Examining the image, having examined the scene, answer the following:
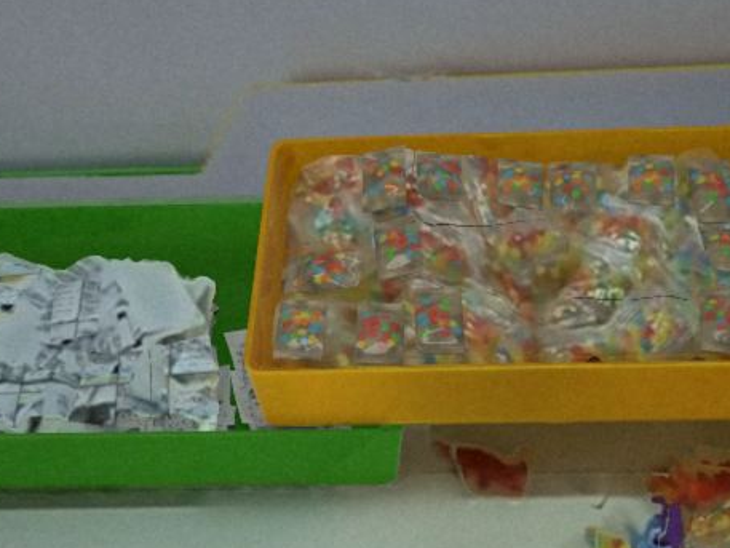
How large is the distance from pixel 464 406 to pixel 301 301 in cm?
8.0

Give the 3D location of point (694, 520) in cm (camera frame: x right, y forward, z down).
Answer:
(12.8, 81.0, 9.6)

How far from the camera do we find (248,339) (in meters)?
0.808

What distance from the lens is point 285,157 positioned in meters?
0.896

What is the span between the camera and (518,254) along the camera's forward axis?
0.845 meters

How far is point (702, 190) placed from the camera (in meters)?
0.860

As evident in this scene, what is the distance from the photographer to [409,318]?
82.6 cm

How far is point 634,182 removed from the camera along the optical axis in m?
0.864

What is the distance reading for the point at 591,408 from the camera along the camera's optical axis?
2.633 feet

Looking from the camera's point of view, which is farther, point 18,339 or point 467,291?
point 18,339

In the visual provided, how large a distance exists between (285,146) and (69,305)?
0.379 ft

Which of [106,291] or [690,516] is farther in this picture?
[106,291]

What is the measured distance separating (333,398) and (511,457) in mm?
87

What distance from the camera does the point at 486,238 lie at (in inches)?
33.43

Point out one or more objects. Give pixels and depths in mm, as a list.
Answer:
- candy sachet (291, 337): 813 mm

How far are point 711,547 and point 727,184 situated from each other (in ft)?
0.506

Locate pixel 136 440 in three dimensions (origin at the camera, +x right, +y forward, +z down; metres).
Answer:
(-0.091, 0.822, 0.066)
